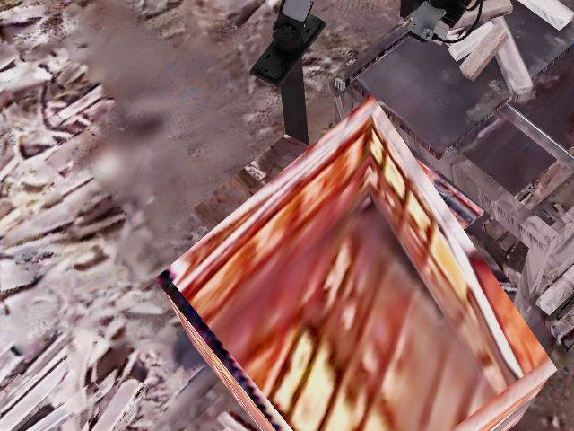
* **viewer distance to pixel x=425, y=423:** 2.30 m
* **the orange crate located at x=270, y=296 camera range:** 2.47 m
* **pixel x=310, y=210 z-depth:** 2.40 m
* **depth of pixel x=268, y=211:** 2.27 m
